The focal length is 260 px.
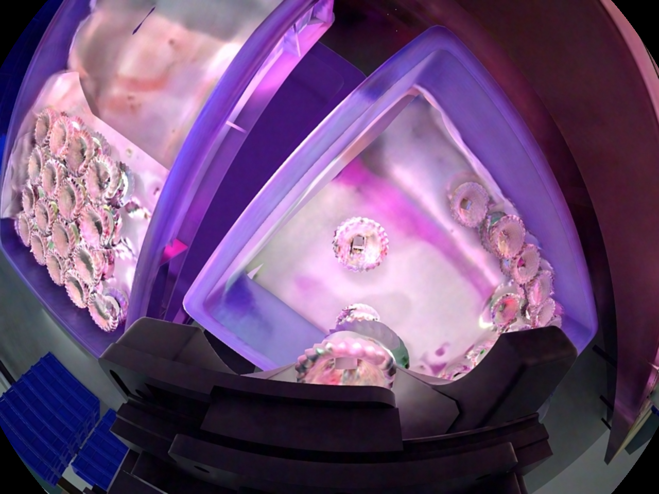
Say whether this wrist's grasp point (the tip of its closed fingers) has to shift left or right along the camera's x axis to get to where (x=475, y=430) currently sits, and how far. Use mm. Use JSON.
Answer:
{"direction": "right", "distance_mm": 16}

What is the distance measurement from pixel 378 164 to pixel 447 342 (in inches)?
12.28

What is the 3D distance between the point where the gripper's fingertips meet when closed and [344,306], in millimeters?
215

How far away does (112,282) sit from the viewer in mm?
304

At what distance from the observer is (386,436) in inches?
1.12

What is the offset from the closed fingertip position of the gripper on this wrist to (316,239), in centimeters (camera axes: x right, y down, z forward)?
(-2.6, -8.6, 18.6)

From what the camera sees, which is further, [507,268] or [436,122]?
[507,268]

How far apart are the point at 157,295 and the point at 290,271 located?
18.4 cm

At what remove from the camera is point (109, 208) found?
241mm

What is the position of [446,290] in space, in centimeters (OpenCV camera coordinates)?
(17.8, 6.7, 36.1)

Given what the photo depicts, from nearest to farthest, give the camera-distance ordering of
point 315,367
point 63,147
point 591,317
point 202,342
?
point 202,342, point 315,367, point 63,147, point 591,317

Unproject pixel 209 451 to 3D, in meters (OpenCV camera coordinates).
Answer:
(-0.016, 0.027, 0.024)

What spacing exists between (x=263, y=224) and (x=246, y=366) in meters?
0.42

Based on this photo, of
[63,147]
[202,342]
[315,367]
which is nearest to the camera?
[202,342]

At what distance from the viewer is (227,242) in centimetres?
22.0

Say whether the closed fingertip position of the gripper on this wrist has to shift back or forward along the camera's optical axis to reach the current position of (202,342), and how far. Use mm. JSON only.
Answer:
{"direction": "back", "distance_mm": 97}

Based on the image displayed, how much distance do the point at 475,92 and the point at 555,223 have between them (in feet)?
0.61

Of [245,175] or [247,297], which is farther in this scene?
[245,175]

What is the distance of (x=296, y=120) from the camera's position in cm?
38.3

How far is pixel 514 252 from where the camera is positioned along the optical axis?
288 millimetres

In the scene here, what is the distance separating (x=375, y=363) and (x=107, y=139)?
41.8 cm

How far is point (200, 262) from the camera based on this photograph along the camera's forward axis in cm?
44.4

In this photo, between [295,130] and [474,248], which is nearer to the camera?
[474,248]

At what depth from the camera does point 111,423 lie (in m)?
0.96

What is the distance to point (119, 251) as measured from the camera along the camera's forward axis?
289 mm

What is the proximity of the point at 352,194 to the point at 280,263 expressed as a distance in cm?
13.0

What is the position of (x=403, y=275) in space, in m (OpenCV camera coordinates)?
(0.104, 0.040, 0.351)
